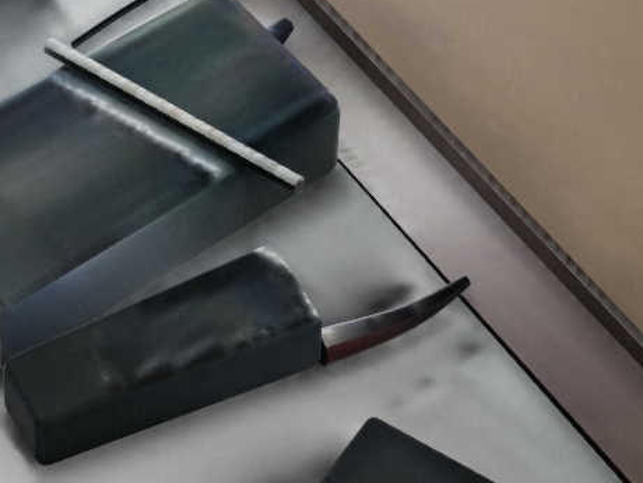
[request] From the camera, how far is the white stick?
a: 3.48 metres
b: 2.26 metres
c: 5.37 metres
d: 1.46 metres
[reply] d
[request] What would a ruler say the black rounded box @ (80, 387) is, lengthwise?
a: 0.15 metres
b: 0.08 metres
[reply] a
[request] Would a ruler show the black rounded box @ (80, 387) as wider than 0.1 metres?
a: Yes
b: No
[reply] b
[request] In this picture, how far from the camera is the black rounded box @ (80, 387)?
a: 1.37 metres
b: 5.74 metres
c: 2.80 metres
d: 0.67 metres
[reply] a
